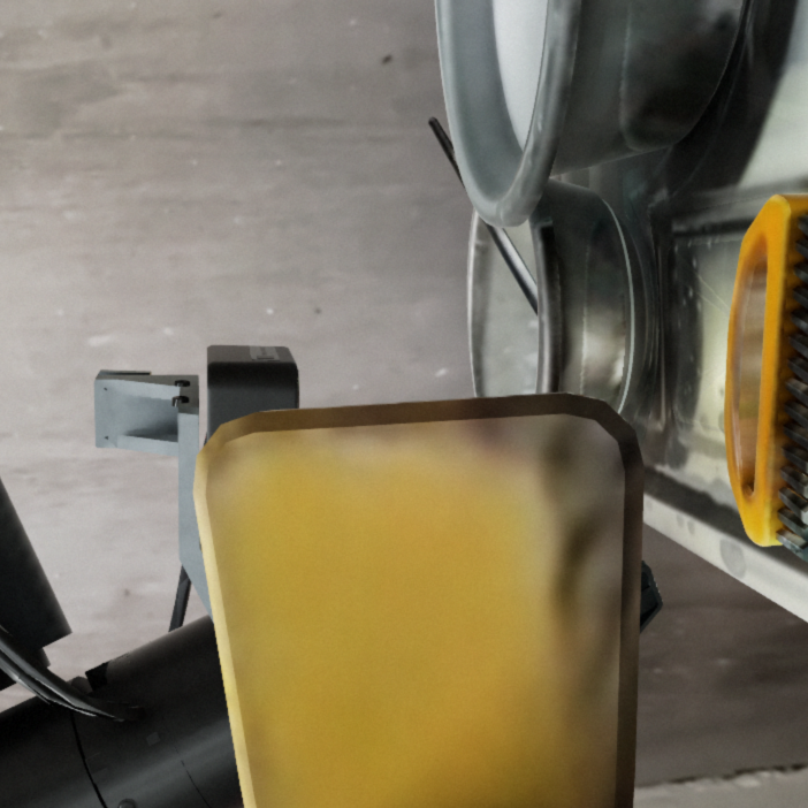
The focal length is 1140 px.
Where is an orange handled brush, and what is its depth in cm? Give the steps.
Location: (792, 412)
Edge pixels: (780, 544), (804, 193)
Size in the image = √((804 - 780)² + (544 - 193)²) = 352 px
Actual size ≈ 11.4 cm
Depth = focal length × actual size / size in the image = 1140 × 11.4 / 352 = 36.9 cm
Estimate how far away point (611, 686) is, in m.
0.09
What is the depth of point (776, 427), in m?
0.38
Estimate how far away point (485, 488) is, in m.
0.09
